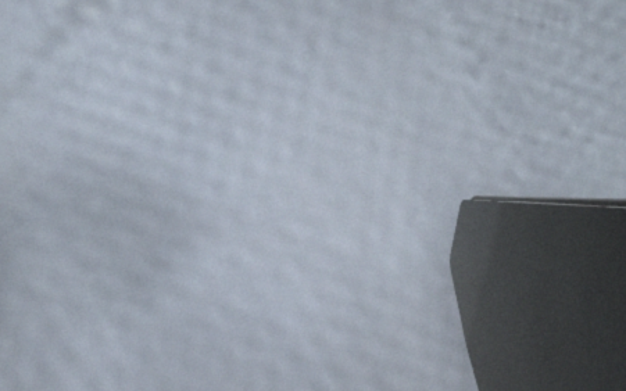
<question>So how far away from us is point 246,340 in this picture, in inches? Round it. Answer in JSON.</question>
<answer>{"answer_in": 5}</answer>
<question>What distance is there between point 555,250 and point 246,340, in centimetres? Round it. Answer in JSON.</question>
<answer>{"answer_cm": 7}</answer>
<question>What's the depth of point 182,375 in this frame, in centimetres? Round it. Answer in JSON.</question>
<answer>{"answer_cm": 13}</answer>
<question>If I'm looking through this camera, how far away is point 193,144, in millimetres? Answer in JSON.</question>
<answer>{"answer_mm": 134}</answer>
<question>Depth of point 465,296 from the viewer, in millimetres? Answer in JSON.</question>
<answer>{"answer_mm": 94}</answer>
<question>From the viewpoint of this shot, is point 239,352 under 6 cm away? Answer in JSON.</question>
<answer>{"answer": false}</answer>
